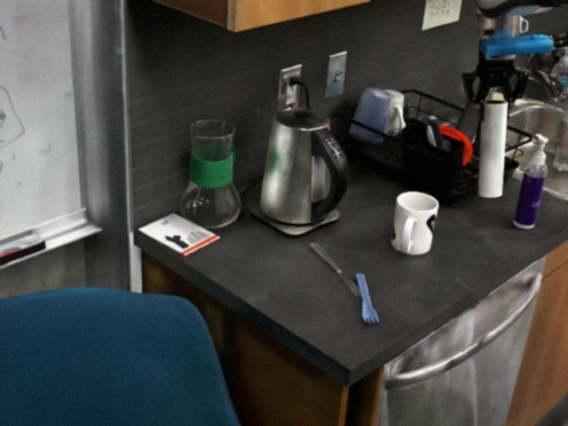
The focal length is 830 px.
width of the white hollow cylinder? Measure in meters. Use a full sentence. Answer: The white hollow cylinder is roughly 0.05 m across.
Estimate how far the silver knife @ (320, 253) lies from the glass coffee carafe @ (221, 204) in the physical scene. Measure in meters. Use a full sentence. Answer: A straight line from the glass coffee carafe @ (221, 204) to the silver knife @ (320, 253) would be 0.23 m long.
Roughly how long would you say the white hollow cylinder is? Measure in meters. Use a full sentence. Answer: Judging from the image, the white hollow cylinder is about 0.21 m long.
